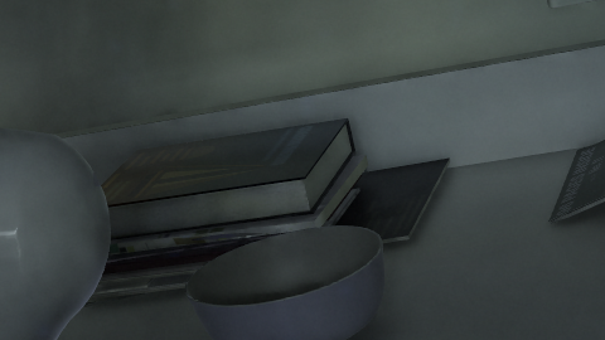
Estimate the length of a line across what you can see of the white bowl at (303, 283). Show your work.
Actual span ≈ 17.5 cm
Edge pixels: (186, 282), (384, 282)
Span in pixels = 384 - 186 = 198 px
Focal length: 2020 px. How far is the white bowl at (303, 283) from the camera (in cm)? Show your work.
Distance from the camera = focal length * actual span / span in pixels = 2020 * 17.5 / 198 = 178.5 cm
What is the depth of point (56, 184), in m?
0.987
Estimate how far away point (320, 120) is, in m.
2.109
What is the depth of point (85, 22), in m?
2.178
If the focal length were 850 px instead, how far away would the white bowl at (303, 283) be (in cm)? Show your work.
Distance from the camera = focal length * actual span / span in pixels = 850 * 17.5 / 198 = 75.1 cm
